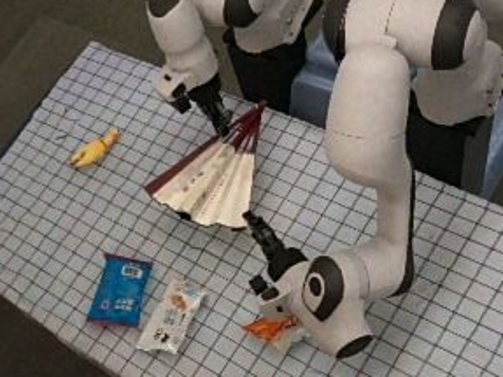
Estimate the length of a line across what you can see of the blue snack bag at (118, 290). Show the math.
Real size ≈ 15.6 cm
Opposite edges: (110, 325), (127, 258)
Apparent size = sqrt((127 - 110)^2 + (325 - 258)^2) = 69 px
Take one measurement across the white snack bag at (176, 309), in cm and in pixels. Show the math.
Real size ≈ 15.1 cm
Opposite edges: (155, 348), (190, 285)
Apparent size = sqrt((190 - 155)^2 + (348 - 285)^2) = 72 px
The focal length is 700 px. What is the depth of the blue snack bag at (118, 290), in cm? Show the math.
Depth = focal length * real size / apparent size = 700 * 15.6 / 69 = 158.3 cm
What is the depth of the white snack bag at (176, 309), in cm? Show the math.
Depth = focal length * real size / apparent size = 700 * 15.1 / 72 = 146.8 cm
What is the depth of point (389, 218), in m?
1.107
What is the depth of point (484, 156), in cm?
171.6
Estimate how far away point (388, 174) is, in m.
1.006
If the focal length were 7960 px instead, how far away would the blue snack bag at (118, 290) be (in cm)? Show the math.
Depth = focal length * real size / apparent size = 7960 * 15.6 / 69 = 1799.7 cm
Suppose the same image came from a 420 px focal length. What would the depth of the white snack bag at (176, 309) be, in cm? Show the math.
Depth = focal length * real size / apparent size = 420 * 15.1 / 72 = 88.1 cm
